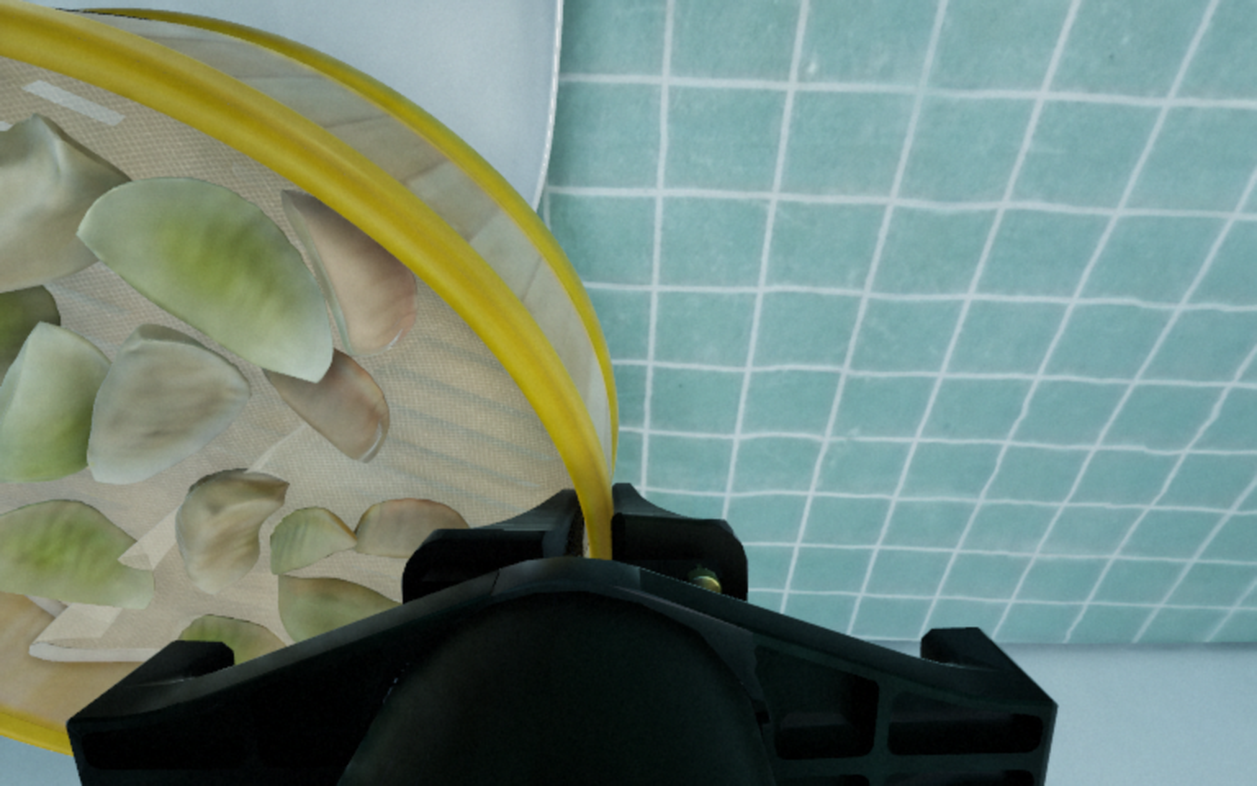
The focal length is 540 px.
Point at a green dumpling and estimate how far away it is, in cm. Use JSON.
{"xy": [246, 271], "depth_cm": 14.0}
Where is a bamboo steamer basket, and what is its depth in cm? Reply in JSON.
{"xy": [478, 215], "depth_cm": 13.9}
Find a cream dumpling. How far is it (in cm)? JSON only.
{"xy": [175, 411], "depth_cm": 15.9}
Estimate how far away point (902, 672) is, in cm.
7.8
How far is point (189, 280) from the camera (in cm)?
12.9
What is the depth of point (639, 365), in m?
0.262
